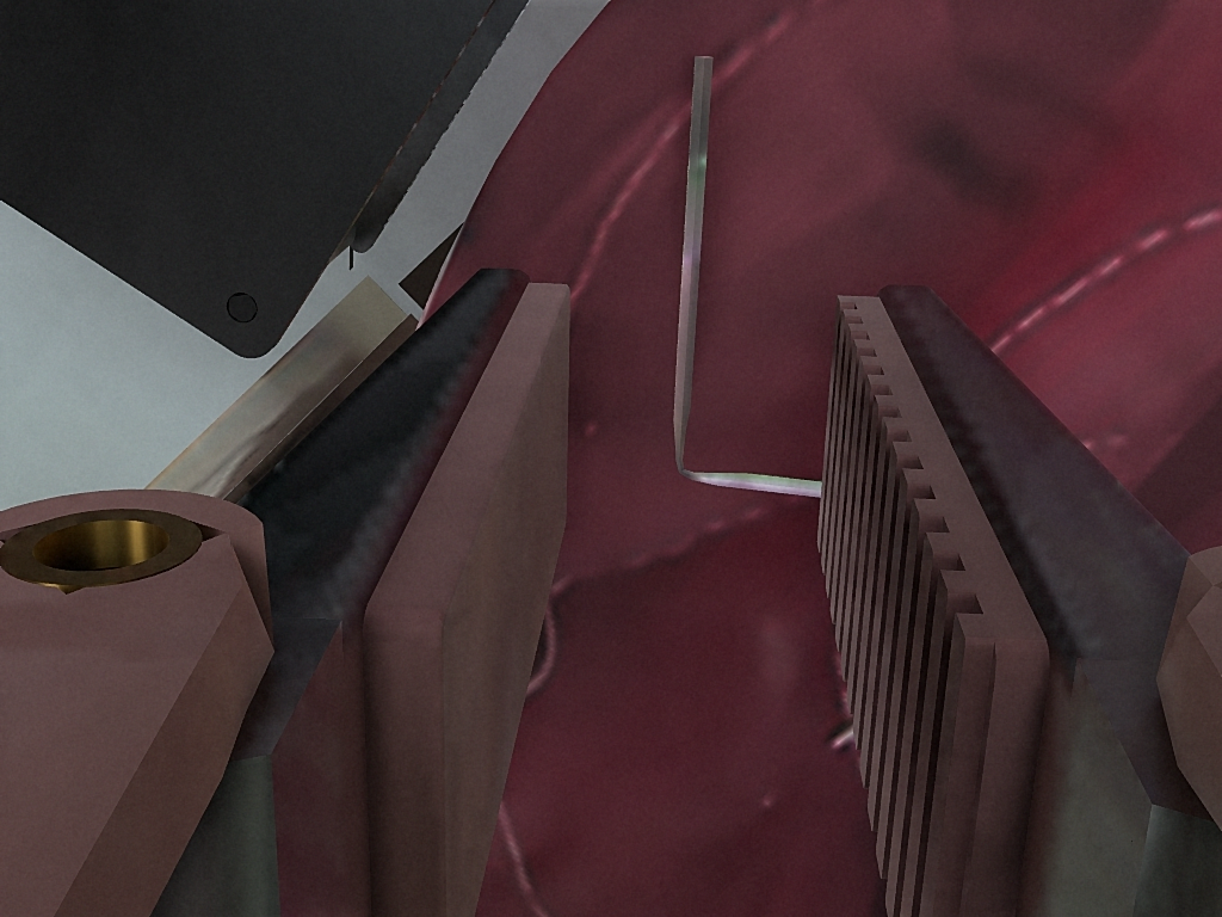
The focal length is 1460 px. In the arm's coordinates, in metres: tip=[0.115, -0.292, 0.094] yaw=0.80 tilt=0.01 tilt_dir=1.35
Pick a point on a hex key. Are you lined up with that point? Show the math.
Hex key: at (683, 354)
Going straight down, the gripper lands at: (695, 299)
Error right in the image ≈ -0.001 m
Error up in the image ≈ -0.006 m
Image right, in the arm's axes = (cos(yaw), sin(yaw)) = (cos(0.80), sin(0.80)) = (0.697, 0.717)
Image up, in the arm's axes = (-sin(yaw), cos(yaw)) = (-0.717, 0.697)
Move = error right × image right + error up × image up = -0.001 × (0.697, 0.717) + (-0.006) × (-0.717, 0.697) = (0.004, -0.005) m
Target = tip + move = (0.115, -0.292) + (0.004, -0.005) = (0.119, -0.297) m
Distance to move = √(0.004² + (-0.005)²) = 0.006 m
Lined up (within 0.02 m)? 0.006 < 0.02, so yes
